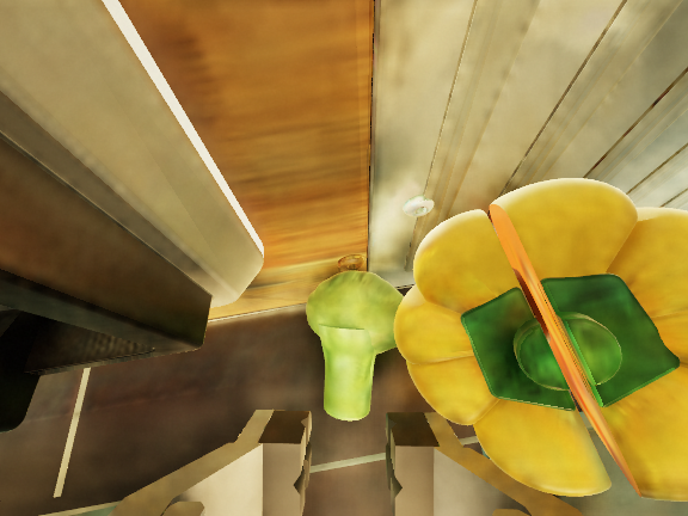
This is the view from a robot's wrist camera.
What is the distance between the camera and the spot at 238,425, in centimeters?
9.2cm.
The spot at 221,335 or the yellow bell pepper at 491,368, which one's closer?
The yellow bell pepper at 491,368.
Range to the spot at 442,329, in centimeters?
4.5cm.
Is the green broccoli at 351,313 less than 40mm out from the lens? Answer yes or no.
No.
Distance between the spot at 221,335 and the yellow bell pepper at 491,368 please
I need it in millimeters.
91mm.
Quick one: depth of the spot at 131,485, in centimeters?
8.6cm.
